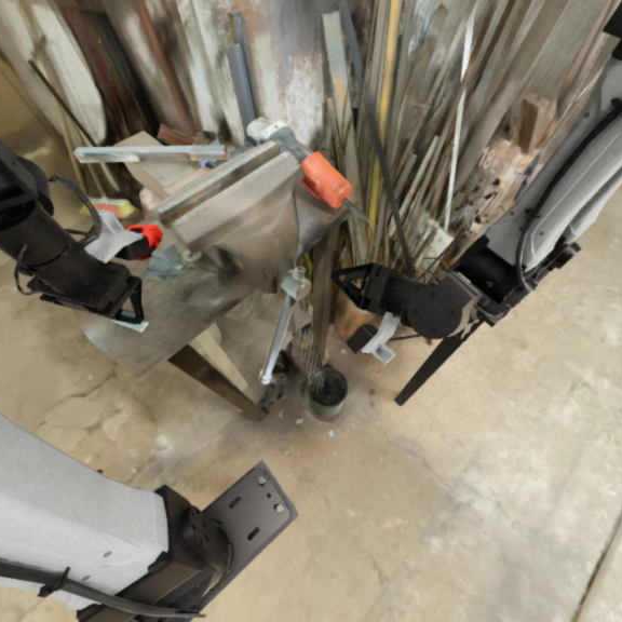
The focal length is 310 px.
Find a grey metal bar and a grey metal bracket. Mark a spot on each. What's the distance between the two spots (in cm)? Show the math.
Grey metal bar: at (201, 150), depth ≈ 54.6 cm
Grey metal bracket: at (172, 266), depth ≈ 56.3 cm
Gap across the image ≈ 21.3 cm
Depth gap = 56.3 - 54.6 = 1.7 cm
Distance = √(gap across the image² + depth gap²) = √(21.3² + 1.7²) = 21.4 cm
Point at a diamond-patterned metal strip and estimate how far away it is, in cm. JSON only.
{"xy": [302, 340], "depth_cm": 110.0}
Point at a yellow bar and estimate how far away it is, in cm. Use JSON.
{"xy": [383, 100], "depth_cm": 77.6}
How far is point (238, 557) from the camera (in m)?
0.342
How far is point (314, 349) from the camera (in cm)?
114.7
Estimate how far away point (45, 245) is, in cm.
32.0
